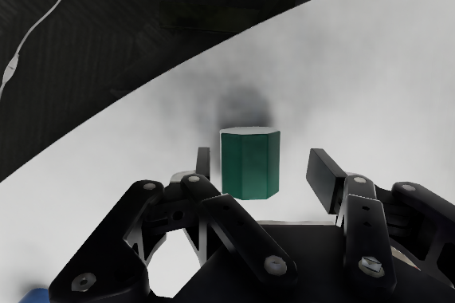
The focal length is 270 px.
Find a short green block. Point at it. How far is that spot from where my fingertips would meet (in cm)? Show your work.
Where the fingertips would meet: pixel (257, 158), depth ≈ 17.1 cm
Short green block: pixel (255, 156), depth ≈ 16.1 cm
Forward = object depth − fingertip depth = 16.1 − 17.1 = -1.0 cm
Right of the fingertips ≈ -0.3 cm
Down from the fingertips ≈ -0.1 cm
Straight-line distance = √(forward² + right² + down²) = √((-1.0)² + (-0.3)² + (-0.1)²) = 1.0 cm
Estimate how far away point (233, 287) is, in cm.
7.2
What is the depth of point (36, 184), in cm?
19.8
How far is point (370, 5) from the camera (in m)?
0.19
